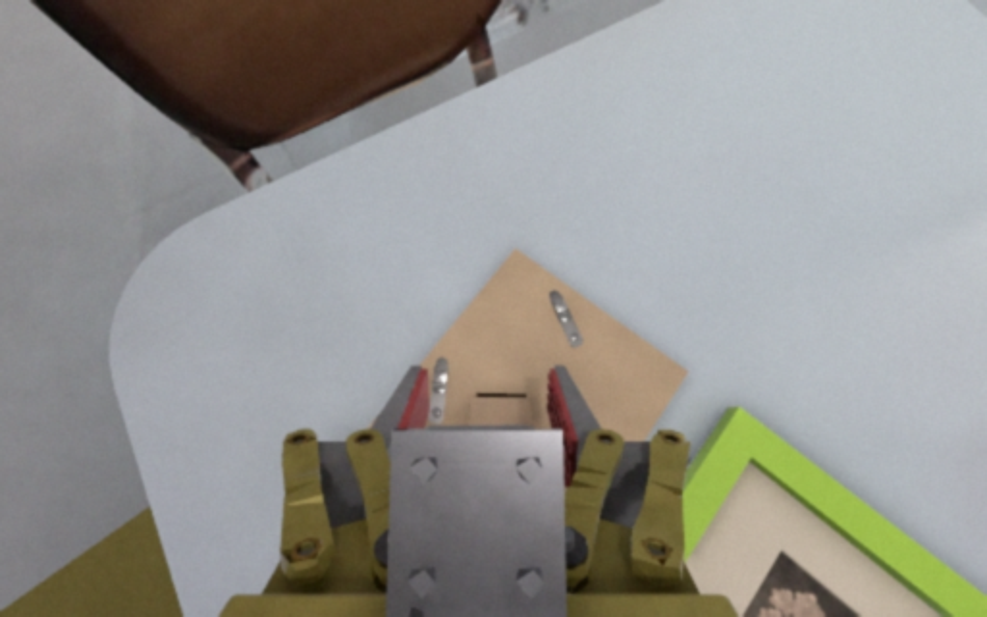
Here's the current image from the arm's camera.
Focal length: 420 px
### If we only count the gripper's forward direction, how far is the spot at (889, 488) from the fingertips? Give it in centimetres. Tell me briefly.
Roughly 2.2 cm ahead of the tips.

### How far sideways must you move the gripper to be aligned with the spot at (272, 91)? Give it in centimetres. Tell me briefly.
Best guess: 20.0 cm left.

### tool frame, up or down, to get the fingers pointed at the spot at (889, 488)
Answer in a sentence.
Move the gripper down.

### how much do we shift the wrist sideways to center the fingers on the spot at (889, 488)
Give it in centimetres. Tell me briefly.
Roughly 22.5 cm right.

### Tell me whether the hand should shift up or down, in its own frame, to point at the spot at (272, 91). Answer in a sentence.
You'd move up.

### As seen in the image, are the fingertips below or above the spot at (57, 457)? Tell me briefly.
In the image, the fingertips are above the spot at (57, 457).

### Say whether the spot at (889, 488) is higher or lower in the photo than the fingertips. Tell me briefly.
In the photo, the spot at (889, 488) appears lower than the fingertips.

